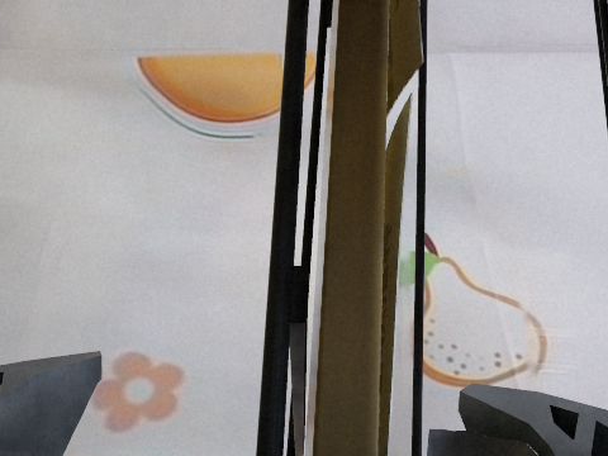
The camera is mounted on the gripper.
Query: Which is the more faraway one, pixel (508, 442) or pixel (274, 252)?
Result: pixel (274, 252)
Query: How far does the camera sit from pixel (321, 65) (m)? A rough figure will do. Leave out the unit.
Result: 0.35
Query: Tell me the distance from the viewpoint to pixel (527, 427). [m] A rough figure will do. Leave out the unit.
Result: 0.10
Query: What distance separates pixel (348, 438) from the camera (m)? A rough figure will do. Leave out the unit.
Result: 0.11
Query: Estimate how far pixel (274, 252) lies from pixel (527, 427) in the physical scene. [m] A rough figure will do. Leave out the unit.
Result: 0.05
